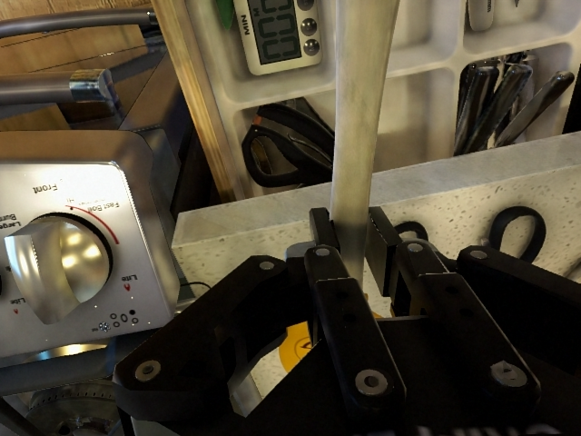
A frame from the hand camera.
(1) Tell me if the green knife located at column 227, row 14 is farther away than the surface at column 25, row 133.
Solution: yes
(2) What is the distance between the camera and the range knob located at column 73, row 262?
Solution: around 215 mm
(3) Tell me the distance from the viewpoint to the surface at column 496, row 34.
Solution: around 323 mm
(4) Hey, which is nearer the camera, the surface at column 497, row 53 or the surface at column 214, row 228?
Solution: the surface at column 214, row 228
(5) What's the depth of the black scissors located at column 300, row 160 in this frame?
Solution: around 355 mm
